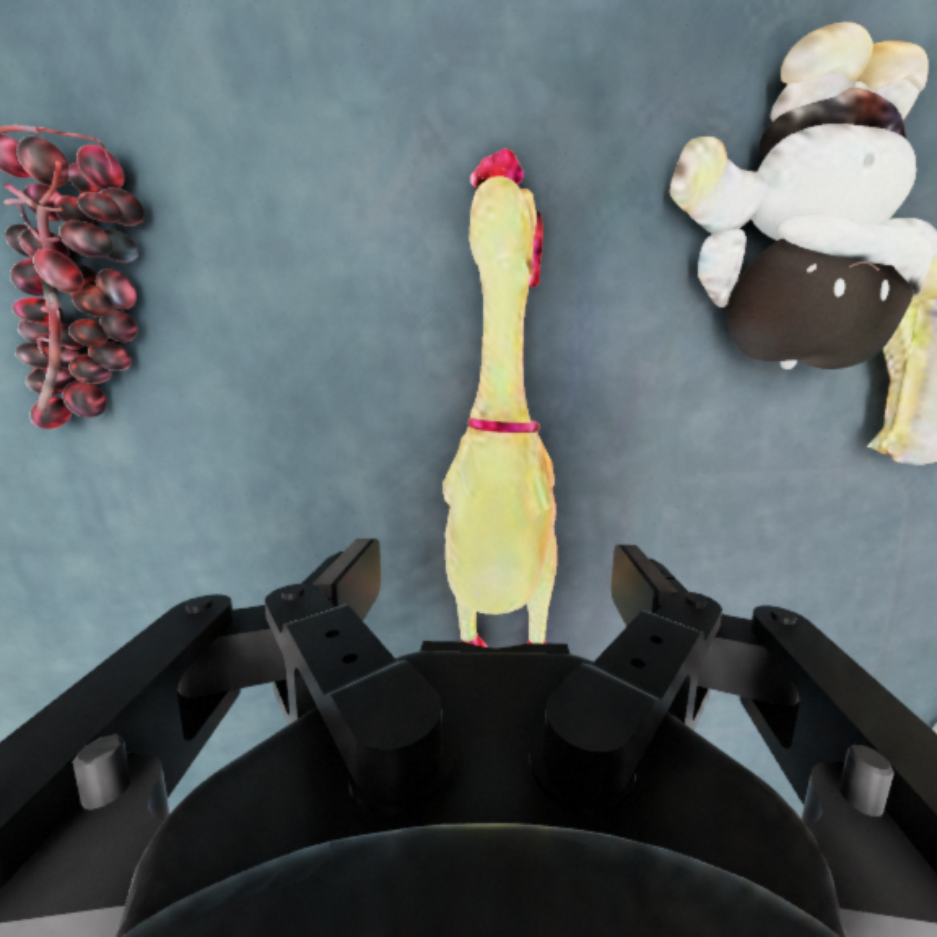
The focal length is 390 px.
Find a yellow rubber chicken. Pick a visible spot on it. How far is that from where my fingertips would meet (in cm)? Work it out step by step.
Where the fingertips would meet: at (496, 562), depth ≈ 15.0 cm
Yellow rubber chicken: at (496, 552), depth ≈ 21.2 cm
Ahead = object depth − fingertip depth = 21.2 − 15.0 = 6.2 cm
Right of the fingertips ≈ -0.2 cm
Down from the fingertips ≈ 1.0 cm
Straight-line distance = √(ahead² + right² + down²) = √(6.2² + (-0.2)² + 1.0²) = 6.3 cm
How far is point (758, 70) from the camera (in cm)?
22.9
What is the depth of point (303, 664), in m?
0.07
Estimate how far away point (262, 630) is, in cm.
9.1
